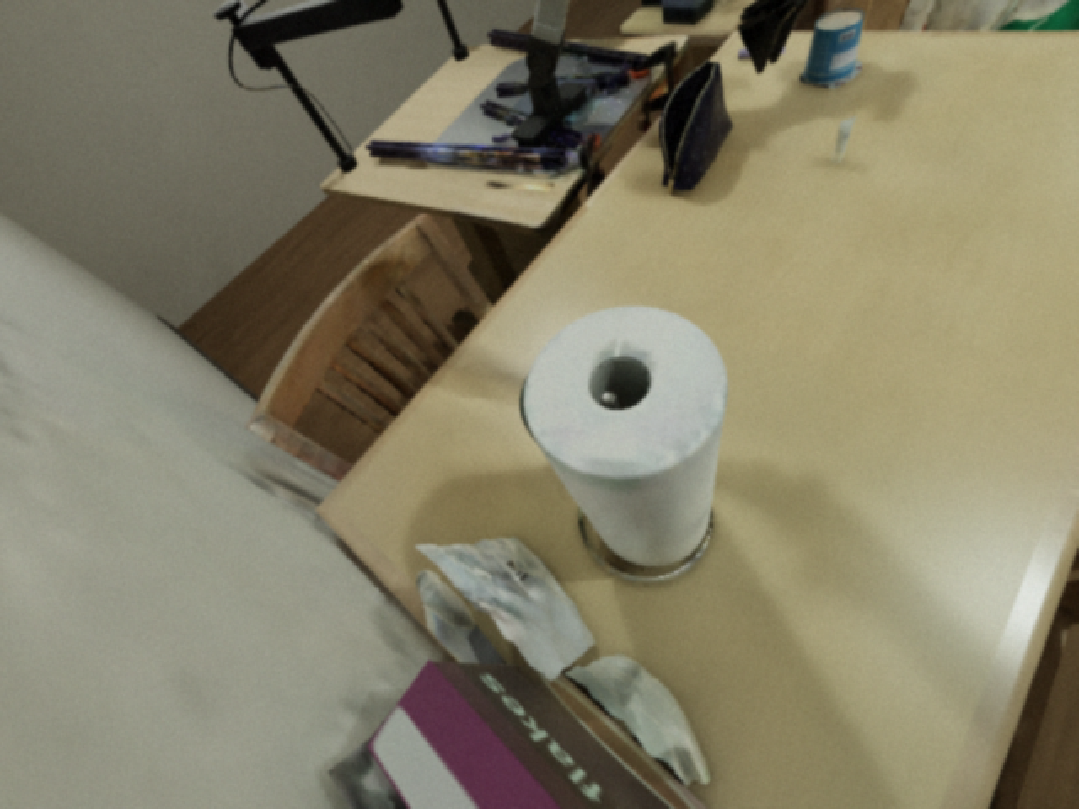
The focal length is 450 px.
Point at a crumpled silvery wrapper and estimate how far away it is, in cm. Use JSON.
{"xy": [536, 594], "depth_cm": 45.1}
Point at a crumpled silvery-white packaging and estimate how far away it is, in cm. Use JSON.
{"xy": [670, 740], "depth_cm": 34.9}
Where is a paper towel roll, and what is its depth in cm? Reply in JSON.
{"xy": [653, 513], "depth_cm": 33.0}
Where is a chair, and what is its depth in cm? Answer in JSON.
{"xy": [275, 408], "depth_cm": 68.7}
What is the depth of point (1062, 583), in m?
0.406
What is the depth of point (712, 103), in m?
0.737
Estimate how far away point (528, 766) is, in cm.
22.3
